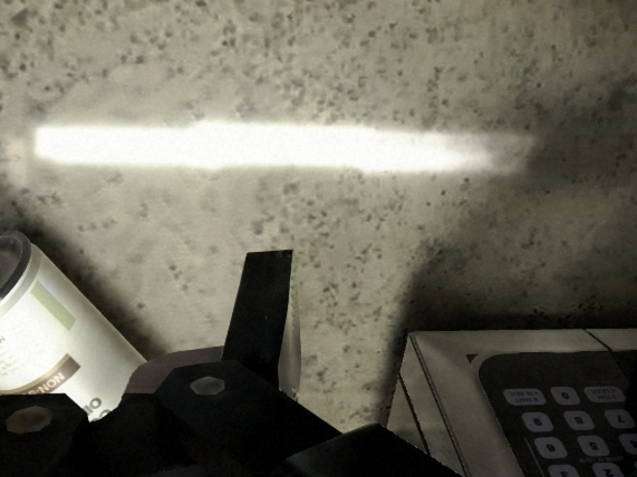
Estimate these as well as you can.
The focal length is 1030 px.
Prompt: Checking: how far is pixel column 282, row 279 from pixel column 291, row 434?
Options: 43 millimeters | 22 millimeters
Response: 43 millimeters

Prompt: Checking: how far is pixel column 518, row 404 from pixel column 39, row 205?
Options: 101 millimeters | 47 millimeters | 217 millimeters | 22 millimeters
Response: 217 millimeters

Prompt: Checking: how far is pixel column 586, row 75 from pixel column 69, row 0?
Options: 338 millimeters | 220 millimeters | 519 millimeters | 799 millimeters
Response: 220 millimeters

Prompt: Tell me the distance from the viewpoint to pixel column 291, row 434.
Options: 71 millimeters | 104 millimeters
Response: 104 millimeters

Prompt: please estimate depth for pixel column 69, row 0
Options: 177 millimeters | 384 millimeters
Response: 384 millimeters

